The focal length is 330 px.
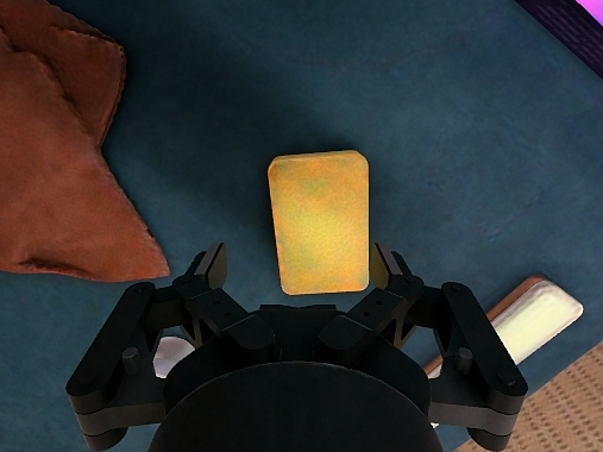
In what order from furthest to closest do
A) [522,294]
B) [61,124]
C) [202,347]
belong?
1. [522,294]
2. [61,124]
3. [202,347]

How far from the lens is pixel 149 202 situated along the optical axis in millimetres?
268

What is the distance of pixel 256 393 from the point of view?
0.215 feet

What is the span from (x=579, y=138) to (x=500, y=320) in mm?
158

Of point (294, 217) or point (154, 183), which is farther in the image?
point (154, 183)

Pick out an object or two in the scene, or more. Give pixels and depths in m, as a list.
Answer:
- yellow sponge [328, 245]: 0.249 m

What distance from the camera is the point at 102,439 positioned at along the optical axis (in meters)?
0.10

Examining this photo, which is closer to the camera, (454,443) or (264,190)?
(264,190)

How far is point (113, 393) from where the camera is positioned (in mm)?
101

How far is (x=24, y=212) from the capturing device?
25.8 centimetres

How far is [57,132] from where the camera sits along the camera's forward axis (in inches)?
9.05

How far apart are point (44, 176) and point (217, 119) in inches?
5.32

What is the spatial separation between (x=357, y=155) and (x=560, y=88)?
0.506 ft

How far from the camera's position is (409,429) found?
0.216ft

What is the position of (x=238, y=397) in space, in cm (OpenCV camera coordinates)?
(-1.3, 3.4, 6.6)

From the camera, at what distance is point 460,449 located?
669 mm

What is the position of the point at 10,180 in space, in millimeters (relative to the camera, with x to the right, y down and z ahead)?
(-218, -34, 247)

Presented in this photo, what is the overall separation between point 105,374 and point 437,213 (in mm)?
248
